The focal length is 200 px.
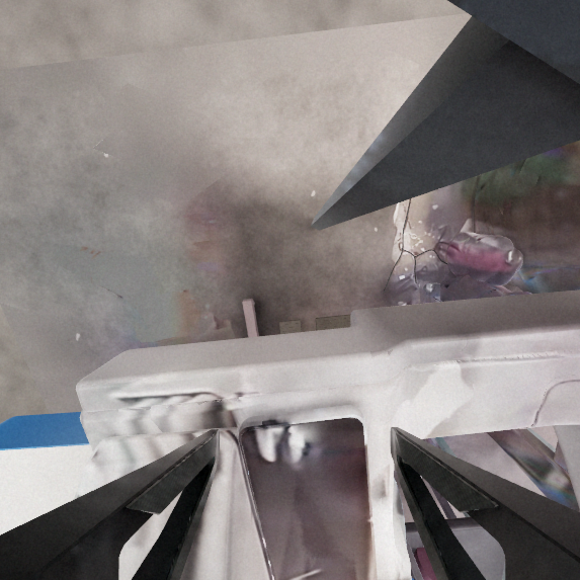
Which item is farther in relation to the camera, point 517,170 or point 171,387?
point 517,170

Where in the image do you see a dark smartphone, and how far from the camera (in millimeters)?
[311, 507], 134 millimeters

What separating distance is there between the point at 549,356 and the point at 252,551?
22.1 cm

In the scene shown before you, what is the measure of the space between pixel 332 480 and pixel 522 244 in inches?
36.67

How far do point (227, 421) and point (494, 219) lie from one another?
1.022m

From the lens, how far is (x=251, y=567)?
0.407ft

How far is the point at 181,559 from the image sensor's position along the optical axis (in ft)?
0.253

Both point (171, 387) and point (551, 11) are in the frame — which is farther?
point (171, 387)

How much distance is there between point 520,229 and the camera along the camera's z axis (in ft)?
1.976

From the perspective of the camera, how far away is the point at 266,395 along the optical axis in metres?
0.130

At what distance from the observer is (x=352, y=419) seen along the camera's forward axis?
115 mm

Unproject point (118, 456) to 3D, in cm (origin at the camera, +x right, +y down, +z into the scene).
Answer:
(-9.7, 9.5, 12.6)

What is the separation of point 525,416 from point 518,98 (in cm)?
19.7

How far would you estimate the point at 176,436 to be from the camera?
0.428ft

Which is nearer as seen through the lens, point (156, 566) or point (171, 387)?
point (156, 566)

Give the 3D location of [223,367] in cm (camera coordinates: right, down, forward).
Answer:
(-3.9, 4.7, 12.8)

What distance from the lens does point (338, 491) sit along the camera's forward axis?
5.11 inches

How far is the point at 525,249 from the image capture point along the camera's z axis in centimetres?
61.0
